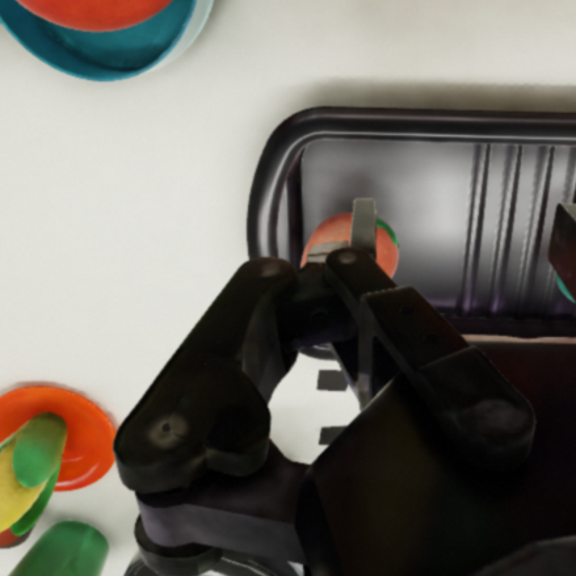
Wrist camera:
**is the spot at pixel (260, 383) nearer to camera compared to the toy corn at pixel (22, 473)
[A] Yes [B] No**
[A]

**Tell me the distance from the camera to the spot at pixel (45, 154).
[A] 17.9 centimetres [B] 30.3 centimetres**
[B]

**How far is the toy corn at pixel (22, 473) away from the spot at pixel (45, 154)?
[A] 20.3 centimetres [B] 42.8 centimetres**
[A]

**Please compute the straight-line distance between the spot at pixel (462, 504) and the spot at pixel (483, 169).
[A] 7.7 centimetres [B] 22.8 centimetres [C] 13.2 centimetres [D] 39.3 centimetres**
[B]

**So how far away from us is the spot at pixel (462, 504) in this picture?
[A] 4.5 centimetres [B] 6.9 centimetres**
[B]

**Is the spot at pixel (193, 225) farther from the camera than the spot at pixel (263, 25), or is it the other way around?
[A] the spot at pixel (193, 225) [B] the spot at pixel (263, 25)**
[A]

